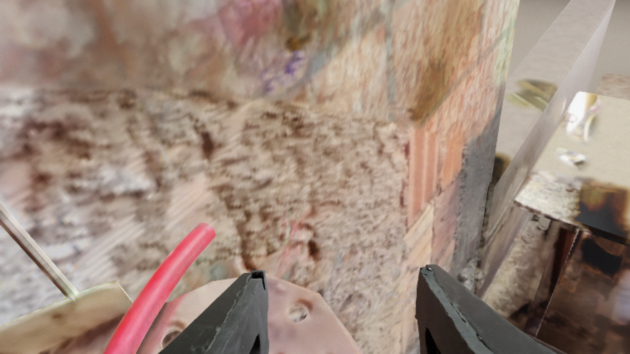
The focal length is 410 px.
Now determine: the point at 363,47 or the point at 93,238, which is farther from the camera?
the point at 363,47

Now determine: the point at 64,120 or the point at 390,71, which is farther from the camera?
the point at 390,71

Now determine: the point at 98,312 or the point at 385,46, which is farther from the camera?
the point at 385,46

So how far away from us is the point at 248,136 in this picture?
32.4 cm

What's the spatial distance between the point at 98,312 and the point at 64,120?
9.9 cm

